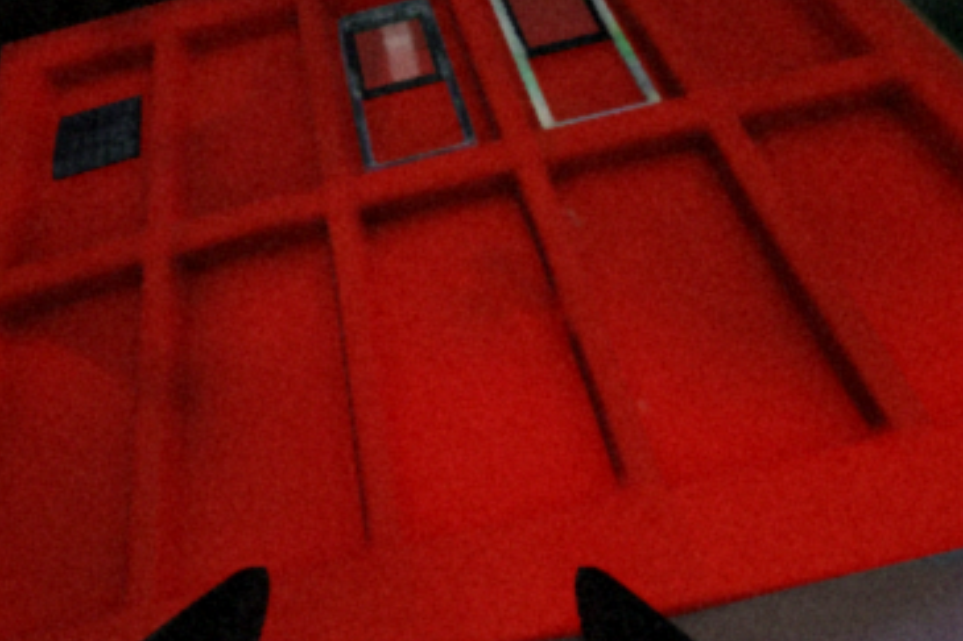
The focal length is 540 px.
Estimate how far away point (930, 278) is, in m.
0.206
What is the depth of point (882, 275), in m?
0.208
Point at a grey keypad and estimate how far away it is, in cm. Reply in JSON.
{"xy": [96, 127], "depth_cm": 30.5}
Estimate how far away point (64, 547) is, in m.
0.207
